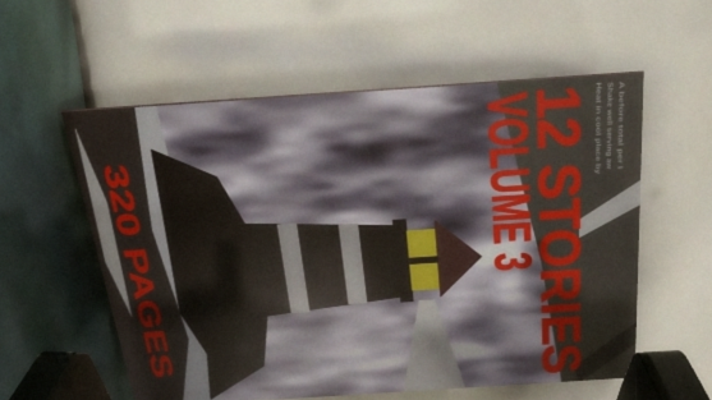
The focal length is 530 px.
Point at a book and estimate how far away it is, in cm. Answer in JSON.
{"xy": [497, 225], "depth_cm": 16.6}
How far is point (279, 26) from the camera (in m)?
0.180
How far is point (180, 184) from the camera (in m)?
0.162
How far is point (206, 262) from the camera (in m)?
0.168
